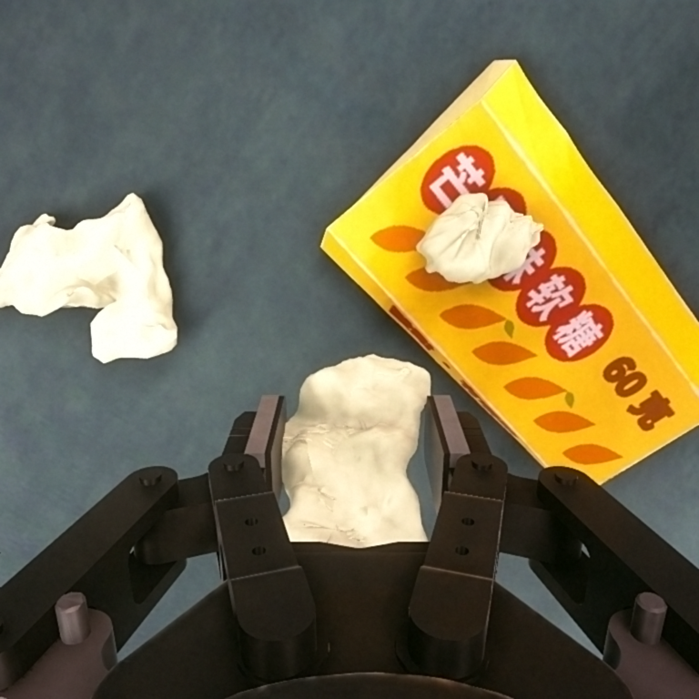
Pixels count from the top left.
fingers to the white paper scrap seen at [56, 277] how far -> 13 centimetres
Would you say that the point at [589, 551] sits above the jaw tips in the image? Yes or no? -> No
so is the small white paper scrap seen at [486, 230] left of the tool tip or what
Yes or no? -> No
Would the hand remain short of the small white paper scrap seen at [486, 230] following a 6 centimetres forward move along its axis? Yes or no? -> No
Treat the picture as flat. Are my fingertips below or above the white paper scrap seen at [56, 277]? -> Below
